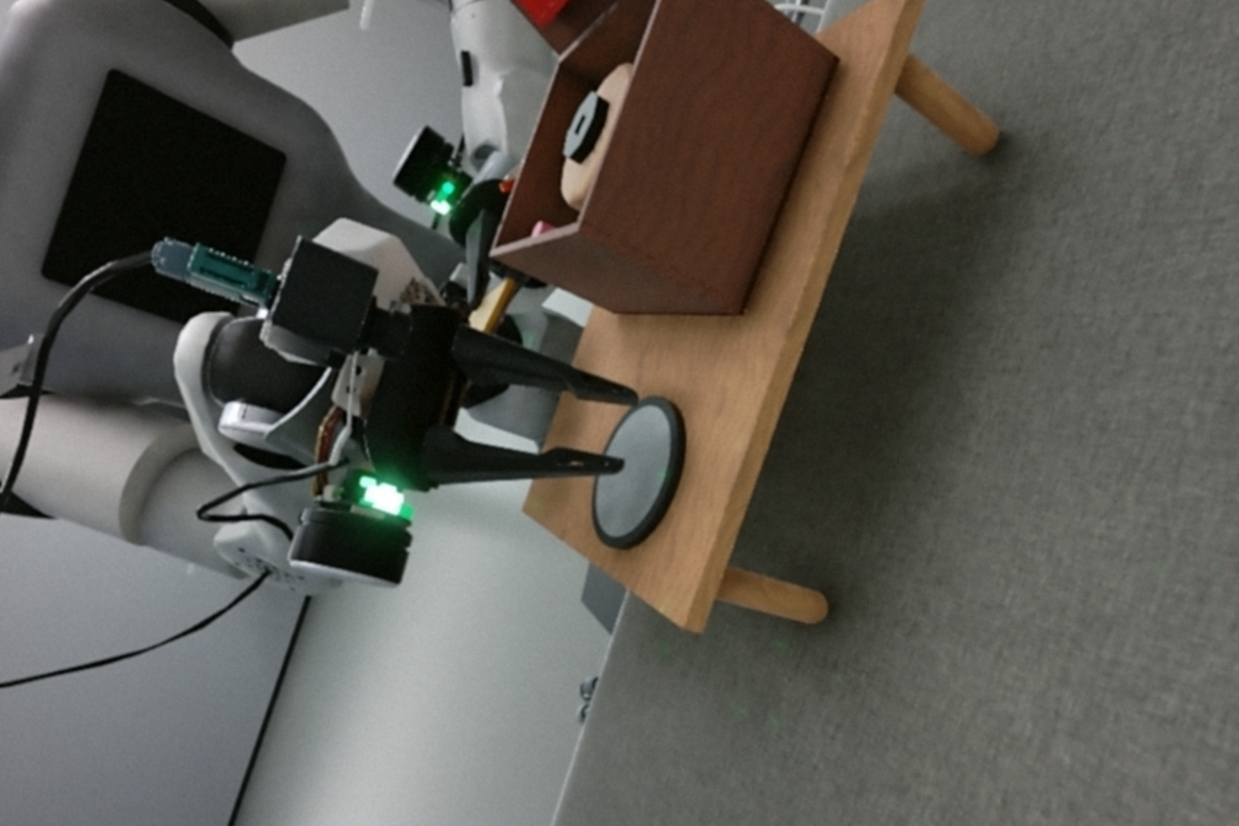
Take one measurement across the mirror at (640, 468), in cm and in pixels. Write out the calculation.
Physical size ≈ 7.0 cm
Opposite edges: (615, 549), (663, 397)
Apparent size = √((663 - 615)² + (549 - 397)²) = 159 px
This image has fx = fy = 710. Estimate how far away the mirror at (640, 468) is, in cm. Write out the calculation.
Depth = focal length × physical size / apparent size = 710 × 7.0 / 159 = 31.3 cm
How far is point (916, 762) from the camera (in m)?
0.252
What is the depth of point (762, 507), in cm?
36.7
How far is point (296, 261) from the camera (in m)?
0.211
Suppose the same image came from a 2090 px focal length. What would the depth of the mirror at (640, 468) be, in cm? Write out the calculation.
Depth = focal length × physical size / apparent size = 2090 × 7.0 / 159 = 92.0 cm
